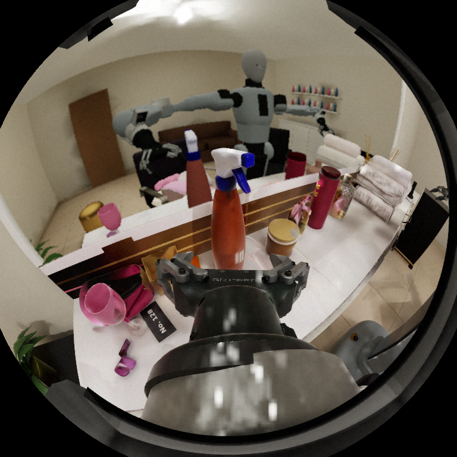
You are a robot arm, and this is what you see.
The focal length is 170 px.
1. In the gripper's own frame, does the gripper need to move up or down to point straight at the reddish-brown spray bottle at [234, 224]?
Move up.
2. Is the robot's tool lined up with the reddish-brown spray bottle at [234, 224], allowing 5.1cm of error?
yes
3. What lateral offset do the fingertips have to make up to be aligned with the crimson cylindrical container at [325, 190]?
For the crimson cylindrical container at [325, 190]: 25.4cm right.
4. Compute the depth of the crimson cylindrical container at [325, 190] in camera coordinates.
It's 40.0cm away.
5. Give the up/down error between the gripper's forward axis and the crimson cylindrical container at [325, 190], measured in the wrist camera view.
10.3cm up.
